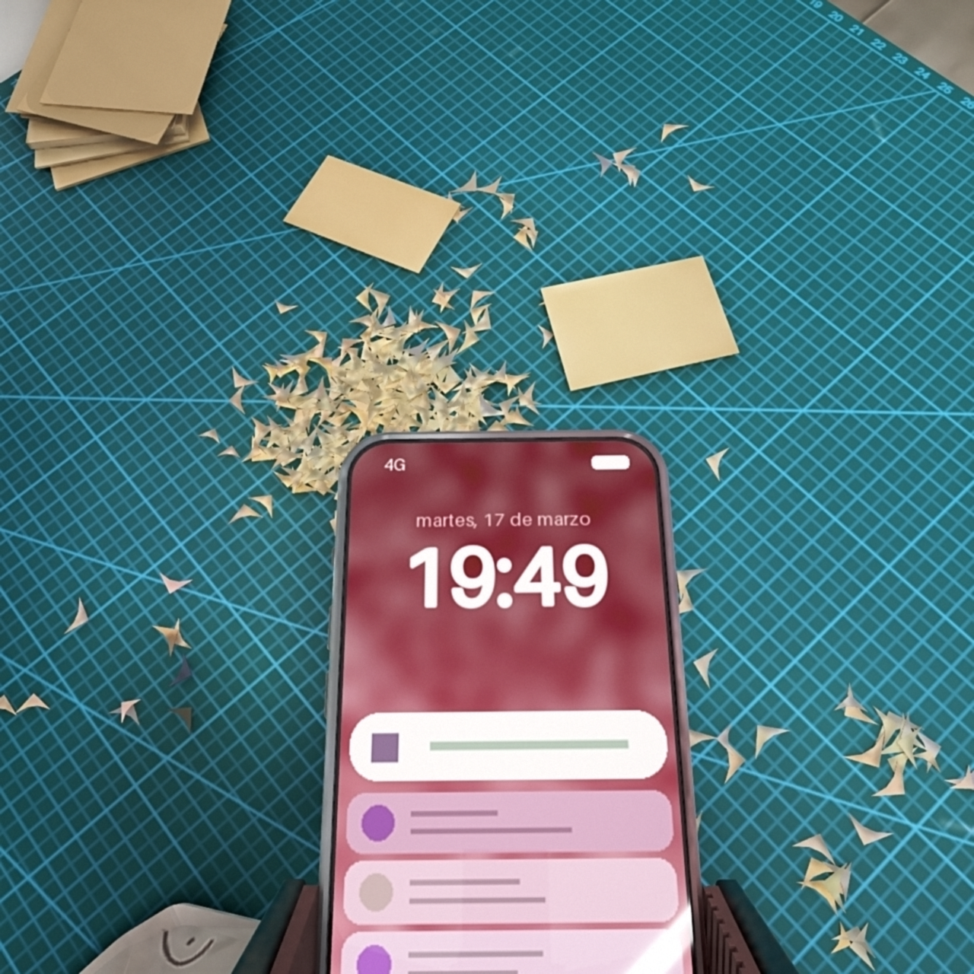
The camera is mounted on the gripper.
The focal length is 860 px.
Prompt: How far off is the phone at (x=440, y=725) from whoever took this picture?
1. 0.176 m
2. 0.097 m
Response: 1

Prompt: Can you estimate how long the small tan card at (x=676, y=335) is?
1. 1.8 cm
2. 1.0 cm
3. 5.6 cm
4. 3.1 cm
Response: 3

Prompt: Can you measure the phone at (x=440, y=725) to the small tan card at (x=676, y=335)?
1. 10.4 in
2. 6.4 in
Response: 2

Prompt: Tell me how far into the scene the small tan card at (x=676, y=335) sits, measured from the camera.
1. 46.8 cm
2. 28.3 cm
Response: 2

